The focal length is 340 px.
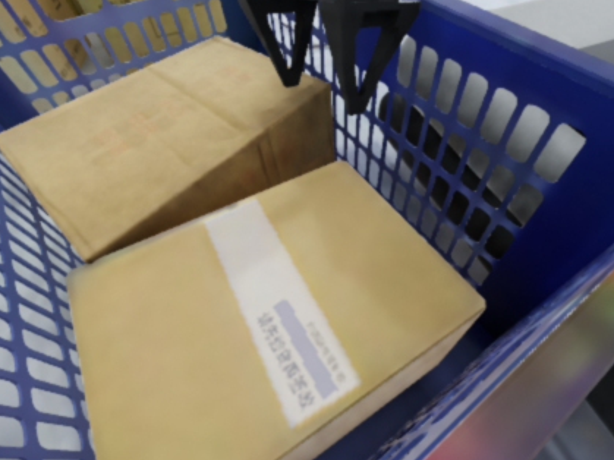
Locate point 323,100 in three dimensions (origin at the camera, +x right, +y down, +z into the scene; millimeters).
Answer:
(18, -129, 328)

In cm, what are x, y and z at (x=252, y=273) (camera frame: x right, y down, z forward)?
(-3.5, 2.8, 23.7)

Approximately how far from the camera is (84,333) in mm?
225

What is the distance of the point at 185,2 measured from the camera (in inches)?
15.38

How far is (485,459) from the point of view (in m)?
0.07

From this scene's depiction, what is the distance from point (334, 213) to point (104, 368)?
0.17m

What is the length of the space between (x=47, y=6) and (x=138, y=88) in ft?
1.62

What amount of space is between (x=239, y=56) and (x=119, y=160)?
17.4cm

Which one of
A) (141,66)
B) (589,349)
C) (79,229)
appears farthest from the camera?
(141,66)

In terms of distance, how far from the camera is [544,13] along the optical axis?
1.077 feet

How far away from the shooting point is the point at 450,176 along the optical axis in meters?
0.27

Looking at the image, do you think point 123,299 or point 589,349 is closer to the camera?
point 589,349

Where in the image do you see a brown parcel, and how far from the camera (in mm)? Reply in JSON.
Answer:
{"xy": [245, 396], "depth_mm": 196}

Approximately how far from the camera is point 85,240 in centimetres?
25.7

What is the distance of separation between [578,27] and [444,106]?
0.17 metres

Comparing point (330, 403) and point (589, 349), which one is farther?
point (330, 403)

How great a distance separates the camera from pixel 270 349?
208 millimetres

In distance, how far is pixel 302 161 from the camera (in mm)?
362
